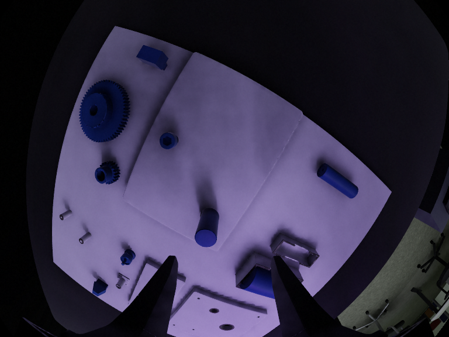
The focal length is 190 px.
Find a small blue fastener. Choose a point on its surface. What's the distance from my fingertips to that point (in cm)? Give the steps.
Where the fingertips would meet: at (224, 262), depth ≈ 10.4 cm
Small blue fastener: at (169, 138), depth ≈ 13.7 cm
Ahead = object depth − fingertip depth = 13.7 − 10.4 = 3.3 cm
Right of the fingertips ≈ -4.2 cm
Down from the fingertips ≈ -8.0 cm
Total distance = √(ahead² + right² + down²) = √(3.3² + (-4.2)² + (-8.0)²) = 9.6 cm
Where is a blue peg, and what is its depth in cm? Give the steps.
Pixel: (207, 234)
Edge pixels: (197, 226), (218, 228)
Span in pixels = √((218 − 197)² + (228 − 226)²) = 21 px
True span ≈ 1.5 cm
Depth = focal length × true span ÷ span in pixels = 190 × 1.5 ÷ 21 = 13.6 cm
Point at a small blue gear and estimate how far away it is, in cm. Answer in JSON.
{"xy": [112, 172], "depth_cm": 15.7}
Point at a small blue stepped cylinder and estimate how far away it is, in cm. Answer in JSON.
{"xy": [130, 254], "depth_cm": 18.0}
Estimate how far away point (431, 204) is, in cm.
18.9
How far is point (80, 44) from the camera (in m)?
0.14
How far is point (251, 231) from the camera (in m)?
0.18
